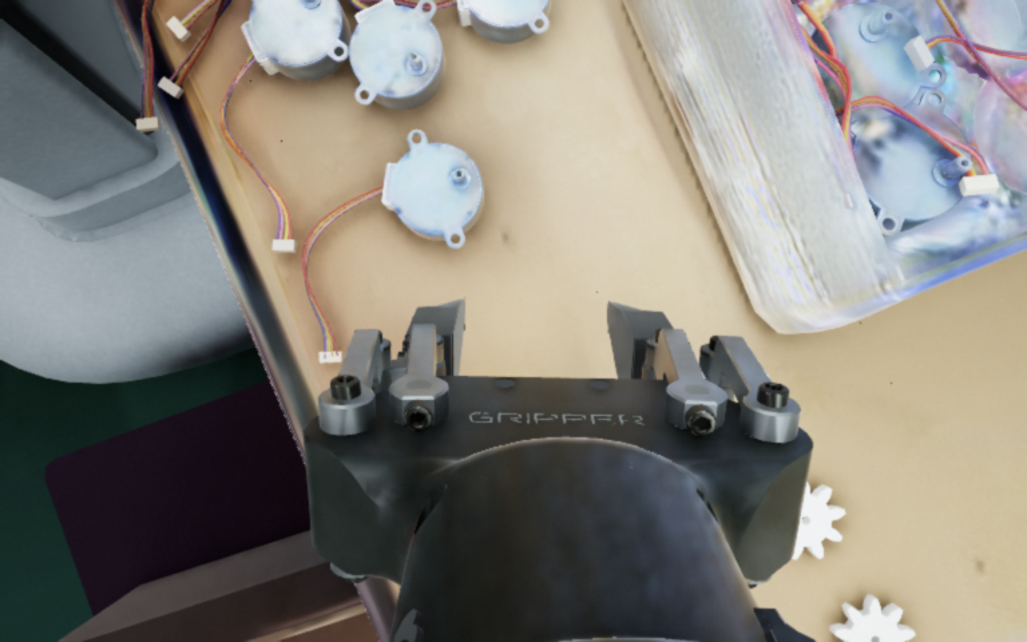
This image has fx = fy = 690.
Query: What's the minimum gripper opening that fits around the grey round wired module near (433,190)? (in mm) Digits only.
Result: 42
Query: Okay, the motor near (873,92) versus the grey round wired module near (433,190): which one's closer to the camera?
Result: motor
